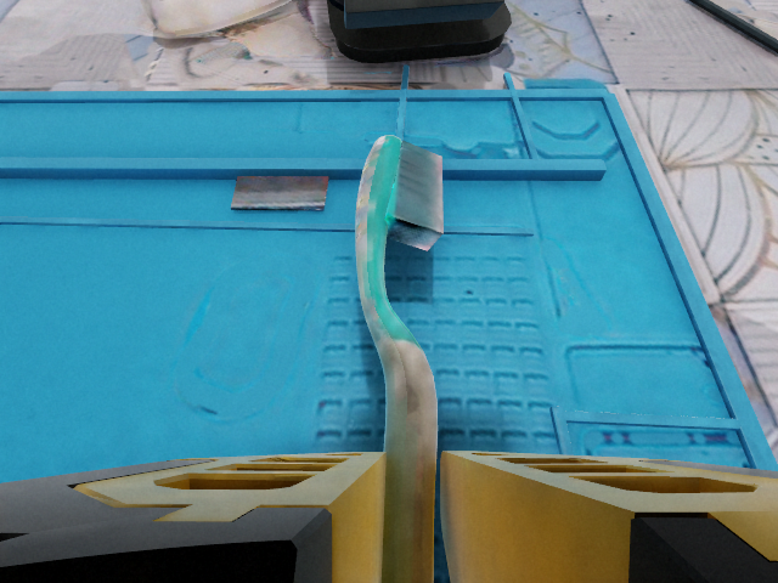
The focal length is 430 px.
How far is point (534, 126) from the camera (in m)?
0.175
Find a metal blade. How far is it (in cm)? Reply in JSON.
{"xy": [287, 188], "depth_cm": 15.5}
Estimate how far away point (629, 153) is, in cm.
16.4
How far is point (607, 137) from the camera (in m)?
0.172
